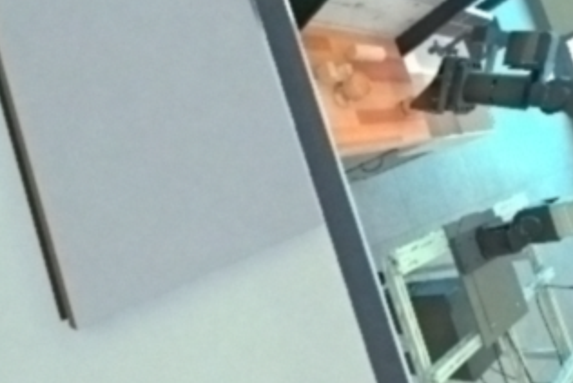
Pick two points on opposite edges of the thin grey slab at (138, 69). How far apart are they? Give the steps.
True size ≈ 21.9 cm
Endpoints: (1, 108), (260, 36)
Size in the image = sqrt((260 - 1)^2 + (108 - 36)^2) = 269 px
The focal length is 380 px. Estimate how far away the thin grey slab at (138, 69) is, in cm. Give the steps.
Depth = focal length * true size / size in the image = 380 * 21.9 / 269 = 30.9 cm
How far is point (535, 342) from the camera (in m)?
1.98
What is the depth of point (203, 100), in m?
0.32
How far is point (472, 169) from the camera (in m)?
2.04
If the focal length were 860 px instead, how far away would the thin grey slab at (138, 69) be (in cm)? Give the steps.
Depth = focal length * true size / size in the image = 860 * 21.9 / 269 = 70.0 cm
